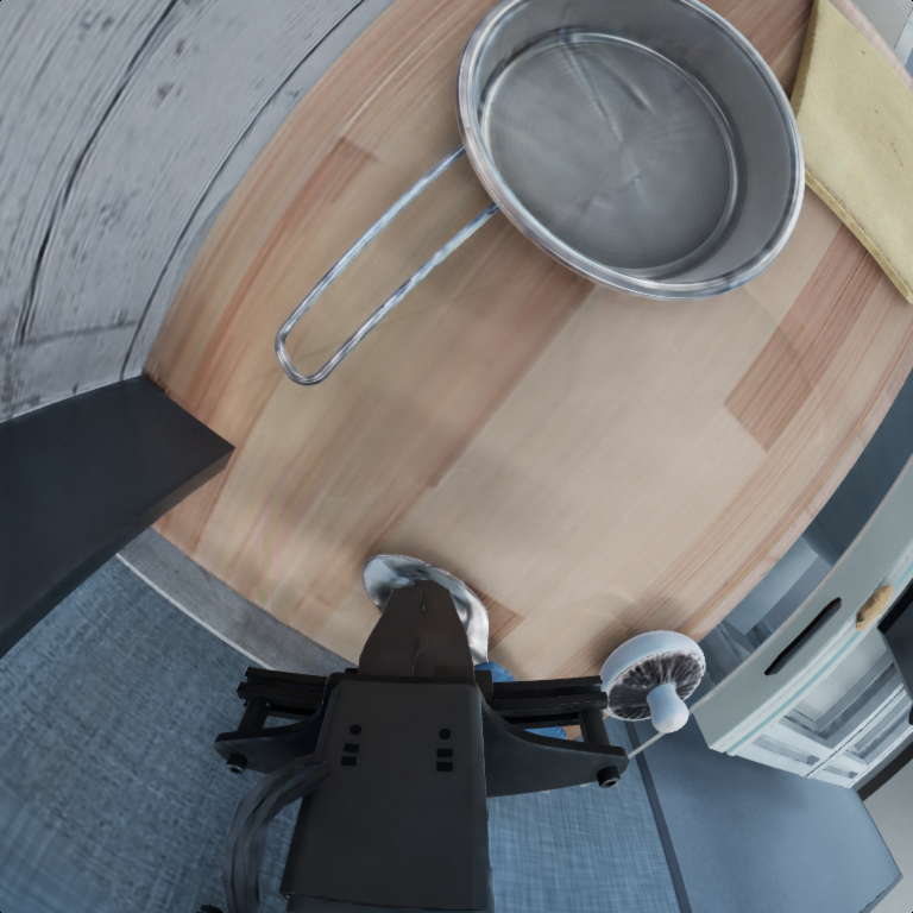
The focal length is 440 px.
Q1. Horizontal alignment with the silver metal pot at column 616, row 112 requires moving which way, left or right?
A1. right

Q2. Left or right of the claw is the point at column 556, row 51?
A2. right

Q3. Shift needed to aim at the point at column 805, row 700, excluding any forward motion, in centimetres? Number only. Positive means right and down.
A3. (31.0, 18.5)

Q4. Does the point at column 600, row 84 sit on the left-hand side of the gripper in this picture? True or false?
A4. false

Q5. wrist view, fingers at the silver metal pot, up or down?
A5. up

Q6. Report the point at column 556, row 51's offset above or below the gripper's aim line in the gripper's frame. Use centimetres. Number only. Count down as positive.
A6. -18.3

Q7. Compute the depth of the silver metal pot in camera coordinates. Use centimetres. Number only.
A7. 10.0

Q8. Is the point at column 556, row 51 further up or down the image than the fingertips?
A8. up

